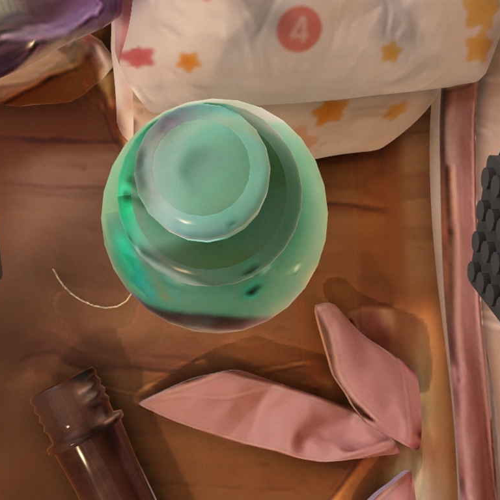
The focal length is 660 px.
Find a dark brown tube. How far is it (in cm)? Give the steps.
Position in the image: (88, 411)
Opposite edges: (57, 459), (126, 432)
Size in the image = sqrt((126 - 57)^2 + (459 - 432)^2) = 74 px
True size: about 2.7 cm
Distance = focal length * true size / size in the image = 660 * 2.7 / 74 = 24.1 cm
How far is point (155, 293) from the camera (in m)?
0.14
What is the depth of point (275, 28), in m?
0.21
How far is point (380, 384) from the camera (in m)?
0.25
